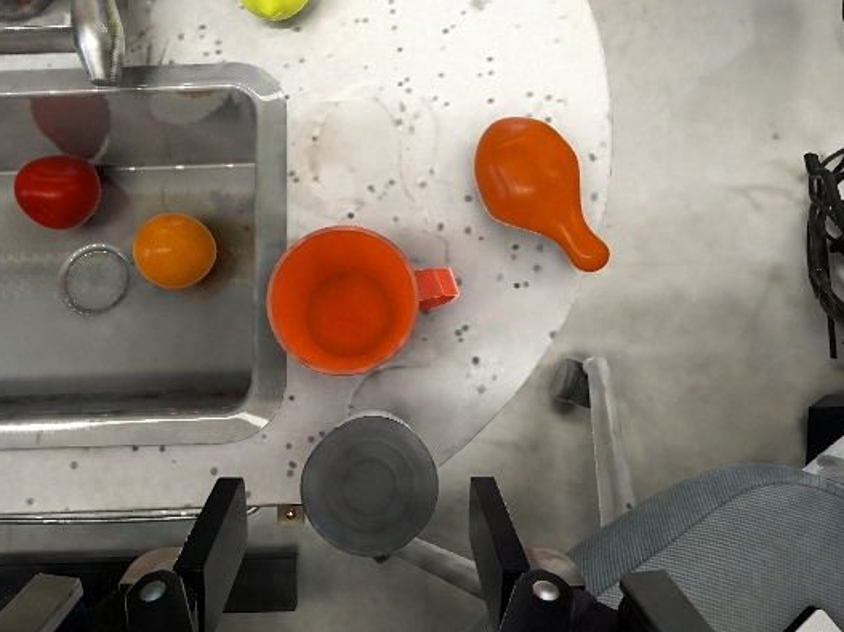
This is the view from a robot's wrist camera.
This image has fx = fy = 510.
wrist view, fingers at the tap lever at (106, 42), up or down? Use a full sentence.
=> In the camera picture, the jaws need to travel toward the tap lever at (106, 42) by going up.
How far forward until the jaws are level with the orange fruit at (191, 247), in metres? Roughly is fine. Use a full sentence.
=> Looking down the gripper's axis, the fingertips are behind the orange fruit at (191, 247) by 0.14m.
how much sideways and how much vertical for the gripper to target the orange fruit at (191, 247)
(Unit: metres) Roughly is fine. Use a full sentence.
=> To line the gripper up with the orange fruit at (191, 247), it should move 0.09m to the left and 0.05m up.
